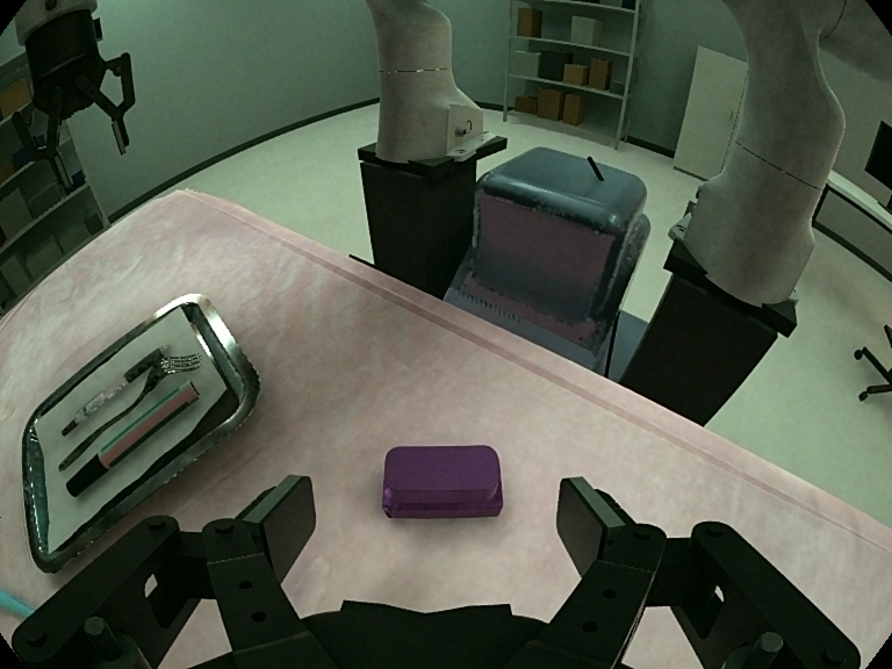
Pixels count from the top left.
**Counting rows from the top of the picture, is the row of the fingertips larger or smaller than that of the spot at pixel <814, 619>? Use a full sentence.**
The row number is smaller for the fingertips.

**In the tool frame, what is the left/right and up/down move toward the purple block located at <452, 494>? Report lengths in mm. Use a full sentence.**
The alignment correction needed for the purple block located at <452, 494> in gripper coordinates is 7 millimeters right and 20 millimeters down.

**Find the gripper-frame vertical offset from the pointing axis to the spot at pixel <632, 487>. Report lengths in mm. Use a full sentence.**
The up/down move of the end effector in its own frame that lines it up with the spot at pixel <632, 487> is 38 millimeters down.

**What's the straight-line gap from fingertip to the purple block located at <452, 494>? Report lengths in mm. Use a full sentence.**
The distance separating the purple block located at <452, 494> from the fingertips is 50 millimeters.

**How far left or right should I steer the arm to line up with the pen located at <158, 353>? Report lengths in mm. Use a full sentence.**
Measured left/right from the fingertips, the pen located at <158, 353> sits 247 millimeters left.

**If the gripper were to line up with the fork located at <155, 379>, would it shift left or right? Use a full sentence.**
For alignment with the fork located at <155, 379>, the direction of travel is left.

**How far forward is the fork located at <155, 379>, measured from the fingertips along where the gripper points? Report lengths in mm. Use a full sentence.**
To be level with the fork located at <155, 379>, the gripper must still advance 108 millimeters.

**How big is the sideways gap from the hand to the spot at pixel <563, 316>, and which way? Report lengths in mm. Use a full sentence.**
The lateral shift required before the jaws line up with the spot at pixel <563, 316> is 165 millimeters right.

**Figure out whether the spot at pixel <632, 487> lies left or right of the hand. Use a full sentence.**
The spot at pixel <632, 487> lies to the gripper's right.

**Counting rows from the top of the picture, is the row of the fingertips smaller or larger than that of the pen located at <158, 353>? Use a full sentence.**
The row number is larger for the fingertips.

